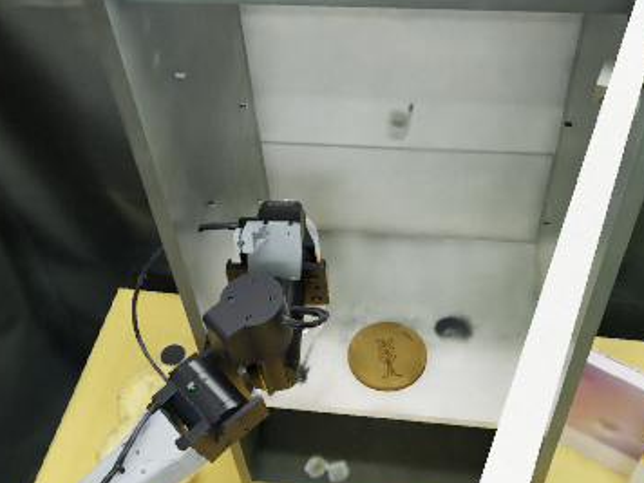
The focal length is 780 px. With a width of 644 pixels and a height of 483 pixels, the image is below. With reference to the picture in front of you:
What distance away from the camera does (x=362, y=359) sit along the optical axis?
956mm

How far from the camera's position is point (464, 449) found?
3.570 ft

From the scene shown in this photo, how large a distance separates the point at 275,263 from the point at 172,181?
13.7 cm

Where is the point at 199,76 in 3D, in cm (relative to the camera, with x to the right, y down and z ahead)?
(-11.5, -15.5, 73.6)

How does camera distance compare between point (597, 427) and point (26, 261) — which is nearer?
point (597, 427)

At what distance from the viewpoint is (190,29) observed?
70.2cm

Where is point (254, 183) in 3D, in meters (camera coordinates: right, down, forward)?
(-0.085, -0.073, 0.982)

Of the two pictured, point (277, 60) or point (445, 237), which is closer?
point (277, 60)

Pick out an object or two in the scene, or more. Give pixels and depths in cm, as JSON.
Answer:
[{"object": "brown coaster", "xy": [371, 357], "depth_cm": 95.6}]

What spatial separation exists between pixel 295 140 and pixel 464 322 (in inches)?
12.45

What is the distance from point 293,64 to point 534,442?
0.703 meters

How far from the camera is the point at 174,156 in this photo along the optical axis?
0.680 m

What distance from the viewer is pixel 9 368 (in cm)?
153.5

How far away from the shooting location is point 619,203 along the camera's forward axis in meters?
0.595

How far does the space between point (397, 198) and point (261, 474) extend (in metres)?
0.426

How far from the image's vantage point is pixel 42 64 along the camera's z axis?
1300mm

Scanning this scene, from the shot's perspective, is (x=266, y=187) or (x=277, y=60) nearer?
(x=277, y=60)

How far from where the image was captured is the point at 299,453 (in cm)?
110.1
